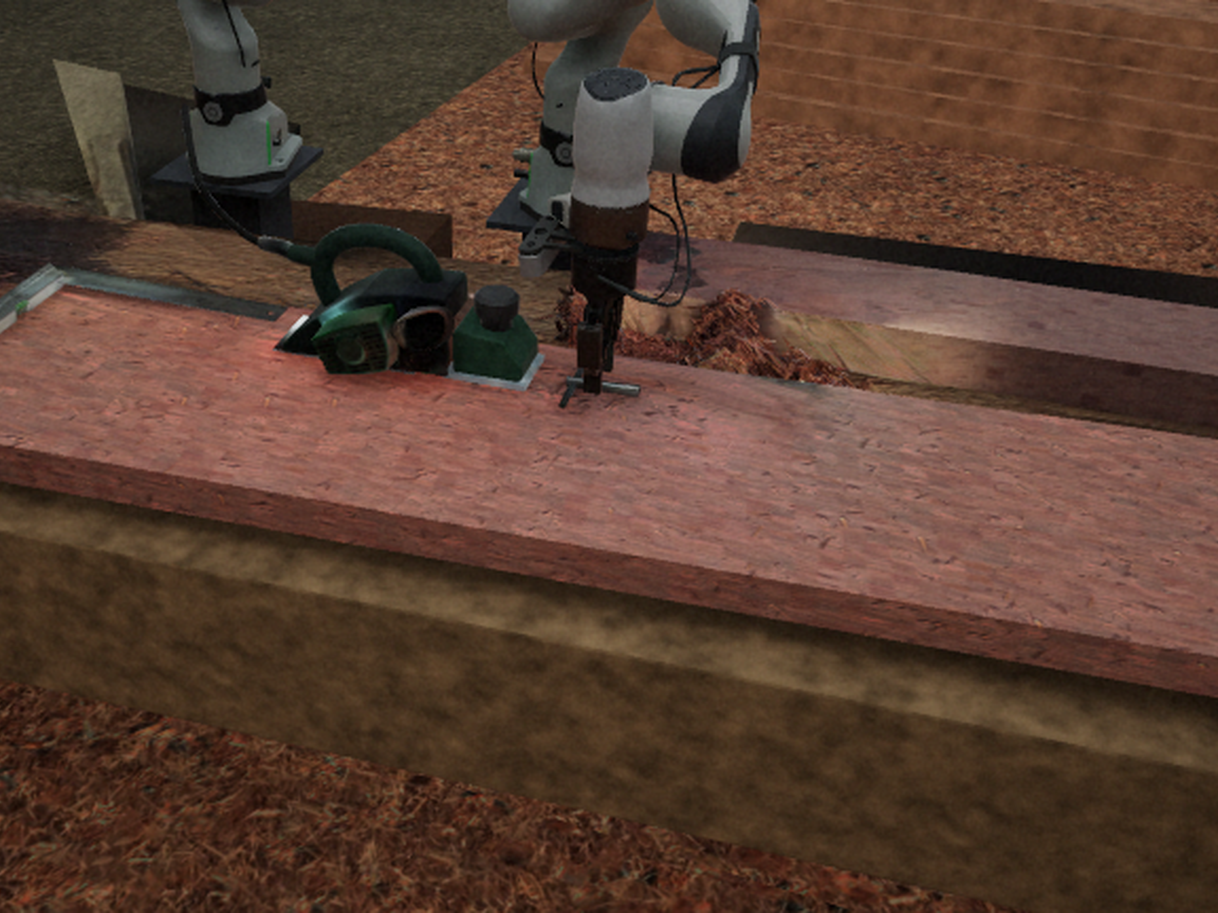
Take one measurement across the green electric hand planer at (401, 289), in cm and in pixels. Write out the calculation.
Actual span ≈ 16.9 cm
Opposite edges: (395, 371), (407, 232)
Span in pixels = √((407 − 395)² + (371 − 232)²) = 140 px
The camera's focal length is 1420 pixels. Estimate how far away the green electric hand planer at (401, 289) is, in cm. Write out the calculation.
Depth = focal length × actual span ÷ span in pixels = 1420 × 16.9 ÷ 140 = 171.4 cm
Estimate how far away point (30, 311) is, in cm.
185.4
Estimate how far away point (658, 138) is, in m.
1.571
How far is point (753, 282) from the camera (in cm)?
197.7
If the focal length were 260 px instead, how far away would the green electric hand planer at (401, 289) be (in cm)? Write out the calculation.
Depth = focal length × actual span ÷ span in pixels = 260 × 16.9 ÷ 140 = 31.4 cm
